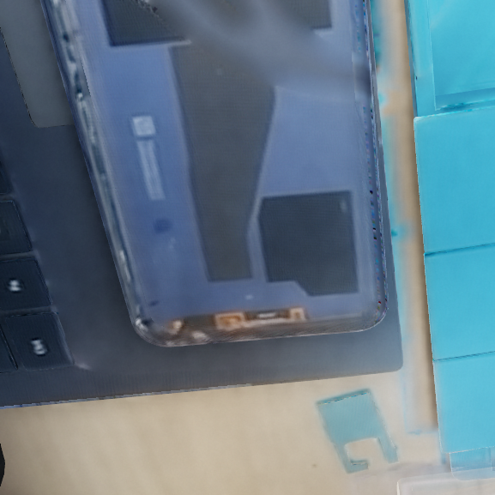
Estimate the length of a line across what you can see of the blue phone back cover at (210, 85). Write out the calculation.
Actual size ≈ 7.7 cm
Edges: (66, 96), (371, 74)
Size in the image = sqrt((371 - 66)^2 + (96 - 74)^2) = 306 px
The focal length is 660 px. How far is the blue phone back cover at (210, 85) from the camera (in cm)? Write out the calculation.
Distance = focal length * actual size / size in the image = 660 * 7.7 / 306 = 16.6 cm
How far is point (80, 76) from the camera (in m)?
0.168
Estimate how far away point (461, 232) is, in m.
0.193
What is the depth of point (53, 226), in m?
0.190
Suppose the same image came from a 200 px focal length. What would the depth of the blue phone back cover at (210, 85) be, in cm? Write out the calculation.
Distance = focal length * actual size / size in the image = 200 * 7.7 / 306 = 5.0 cm
